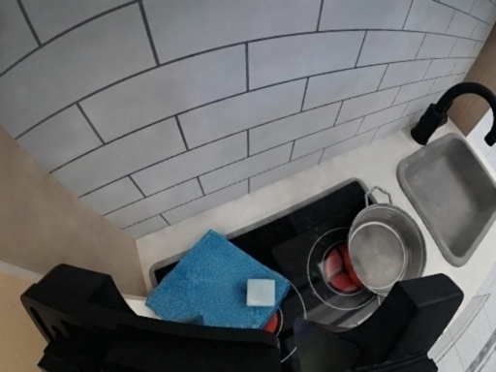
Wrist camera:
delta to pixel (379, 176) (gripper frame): 7 inches to the right, 2 inches up, 7 inches forward.
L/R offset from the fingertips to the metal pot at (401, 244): 7 inches to the right.
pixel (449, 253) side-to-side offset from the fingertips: 10 inches to the right.
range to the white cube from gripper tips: 2 inches.
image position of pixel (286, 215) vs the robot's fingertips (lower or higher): Higher.
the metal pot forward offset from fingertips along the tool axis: 4 inches.
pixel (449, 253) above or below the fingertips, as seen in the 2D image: Above.
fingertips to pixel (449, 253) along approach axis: 3 inches.
